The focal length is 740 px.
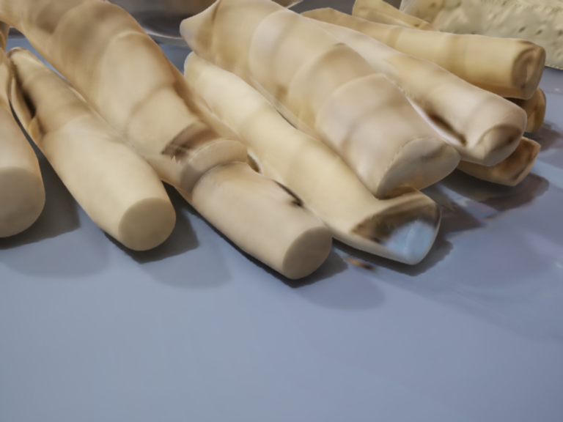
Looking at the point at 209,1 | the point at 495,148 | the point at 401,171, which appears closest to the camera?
the point at 401,171

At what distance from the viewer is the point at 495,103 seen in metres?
0.238

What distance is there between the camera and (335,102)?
0.722ft

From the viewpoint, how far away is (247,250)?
0.694 feet

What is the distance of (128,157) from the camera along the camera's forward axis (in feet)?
0.707

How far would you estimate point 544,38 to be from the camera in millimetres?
364

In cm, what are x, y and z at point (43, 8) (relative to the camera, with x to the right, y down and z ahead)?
(-8.1, -6.9, 25.4)

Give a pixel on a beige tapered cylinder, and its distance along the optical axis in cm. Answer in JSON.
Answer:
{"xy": [297, 85], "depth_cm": 23.3}

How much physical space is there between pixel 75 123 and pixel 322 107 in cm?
7.7

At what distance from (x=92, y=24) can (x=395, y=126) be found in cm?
10.4

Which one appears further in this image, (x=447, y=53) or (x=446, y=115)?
(x=447, y=53)

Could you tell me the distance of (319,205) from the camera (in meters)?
0.217

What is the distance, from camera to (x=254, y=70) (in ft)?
0.827

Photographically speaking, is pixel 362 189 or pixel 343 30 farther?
pixel 343 30

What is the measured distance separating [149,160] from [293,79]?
0.052 m

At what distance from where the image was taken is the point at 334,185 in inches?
8.49

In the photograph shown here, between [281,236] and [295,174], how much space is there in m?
0.028

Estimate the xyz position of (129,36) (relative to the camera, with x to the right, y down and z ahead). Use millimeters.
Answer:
(-48, -55, 235)
